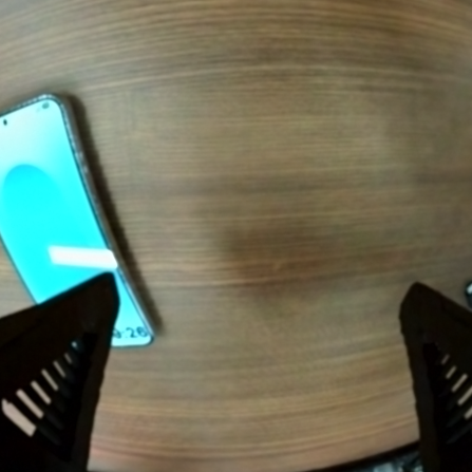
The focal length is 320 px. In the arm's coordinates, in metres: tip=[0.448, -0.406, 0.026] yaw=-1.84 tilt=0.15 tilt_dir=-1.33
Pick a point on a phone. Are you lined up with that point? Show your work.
Phone: pixel (31, 207)
Going straight down, the gripper lands at: (247, 214)
Gap right in the picture: about -0.109 m
Gap up in the picture: about 0.006 m
Picture right, in the arm's axes = (cos(yaw), sin(yaw)) = (cos(-1.84), sin(-1.84)) = (-0.266, -0.964)
Picture up, in the arm's axes = (-sin(yaw), cos(yaw)) = (0.964, -0.266)
Move = gap right * picture right + gap up * picture up = -0.109 * (-0.266, -0.964) + 0.006 * (0.964, -0.266) = (0.035, 0.103) m
Goal = tip + move = (0.448, -0.406) + (0.035, 0.103) = (0.483, -0.303) m
Distance to move = sqrt(0.035^2 + 0.103^2) = 0.109 m
Lined up (within 0.02 m)? 0.109 >= 0.02, so no
